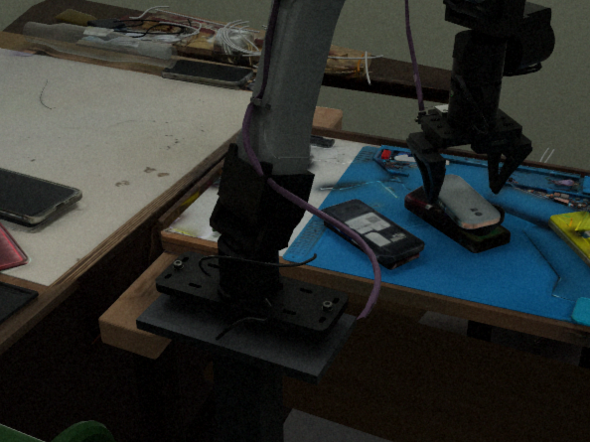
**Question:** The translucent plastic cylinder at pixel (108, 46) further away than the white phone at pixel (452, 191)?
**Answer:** yes

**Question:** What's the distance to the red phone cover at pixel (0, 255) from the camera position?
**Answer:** about 97.0 cm

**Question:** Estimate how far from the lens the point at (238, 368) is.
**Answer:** about 89.5 cm

